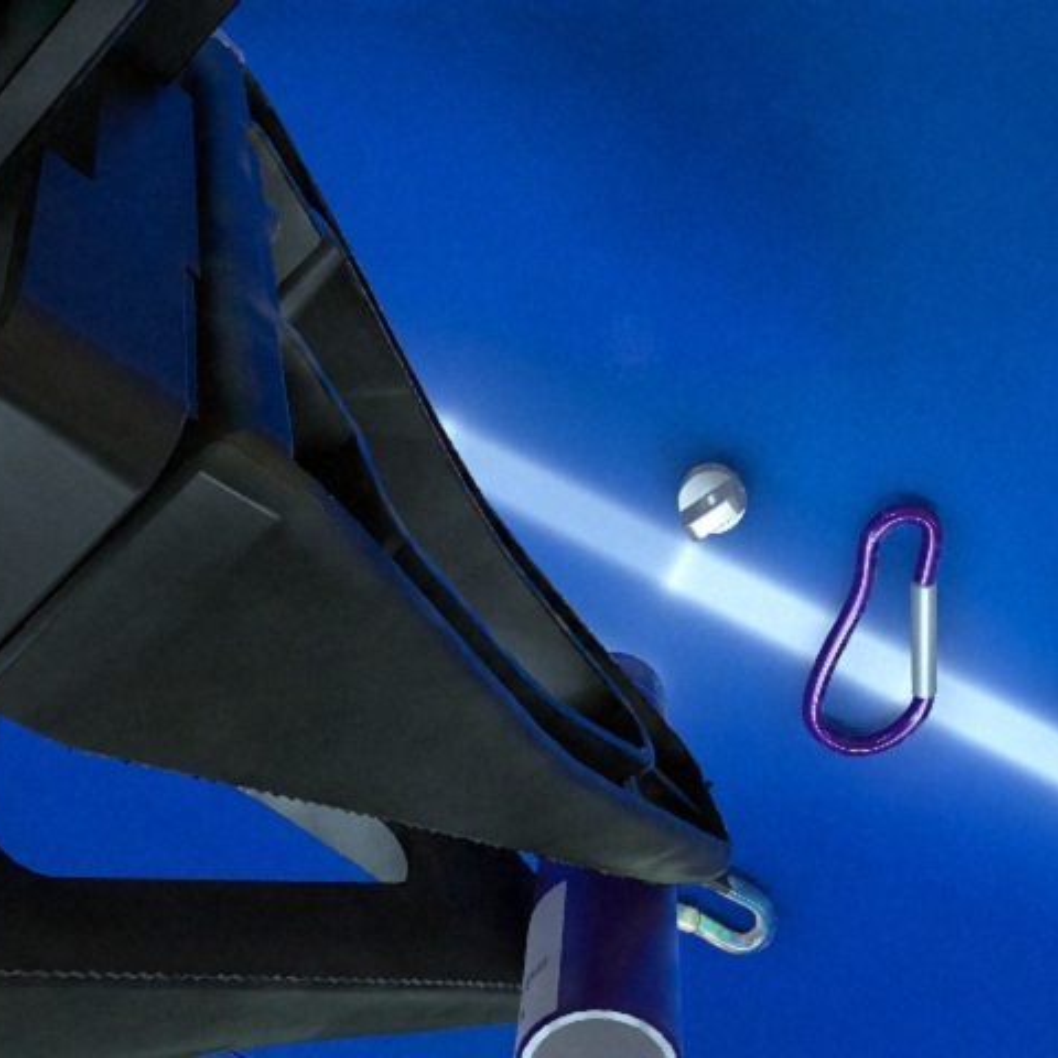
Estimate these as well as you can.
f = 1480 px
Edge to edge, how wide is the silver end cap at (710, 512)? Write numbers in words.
One centimetre.

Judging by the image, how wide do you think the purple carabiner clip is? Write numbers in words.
Two centimetres.

